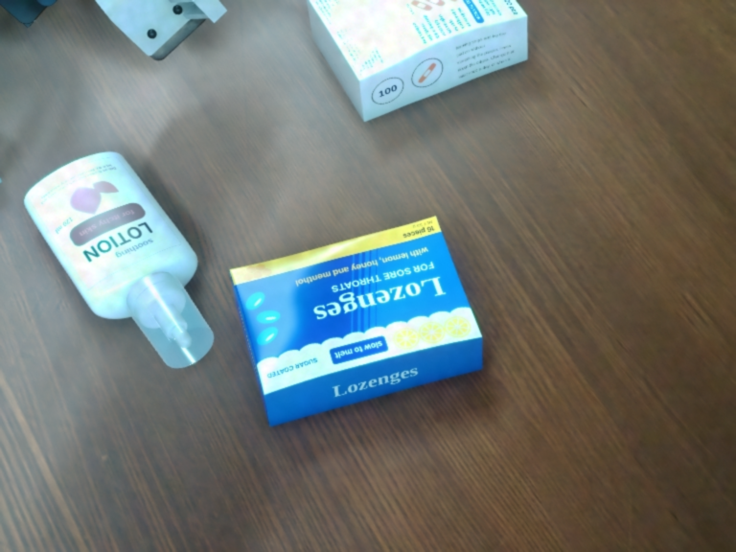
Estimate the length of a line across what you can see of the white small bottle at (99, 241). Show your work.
True span ≈ 6.2 cm
Opposite edges: (63, 266), (157, 203)
Apparent span = √((157 − 63)² + (266 − 203)²) = 113 px
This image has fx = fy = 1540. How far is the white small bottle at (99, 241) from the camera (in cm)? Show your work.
Distance = focal length × true span ÷ apparent span = 1540 × 6.2 ÷ 113 = 84.5 cm
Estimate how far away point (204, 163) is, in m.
0.88
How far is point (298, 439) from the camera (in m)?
0.77
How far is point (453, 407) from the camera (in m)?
0.78
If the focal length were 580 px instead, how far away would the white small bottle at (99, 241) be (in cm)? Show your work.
Distance = focal length × true span ÷ apparent span = 580 × 6.2 ÷ 113 = 31.8 cm
